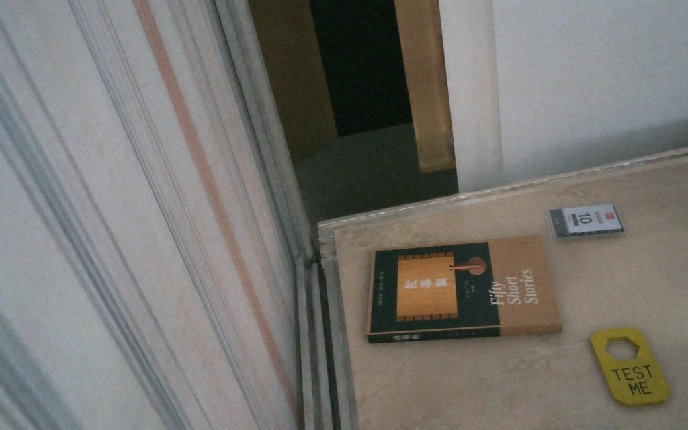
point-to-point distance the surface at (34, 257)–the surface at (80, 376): 5.1 cm.
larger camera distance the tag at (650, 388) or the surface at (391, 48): The surface at (391, 48).
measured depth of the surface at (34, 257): 23.5 cm.
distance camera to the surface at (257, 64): 71.3 cm.
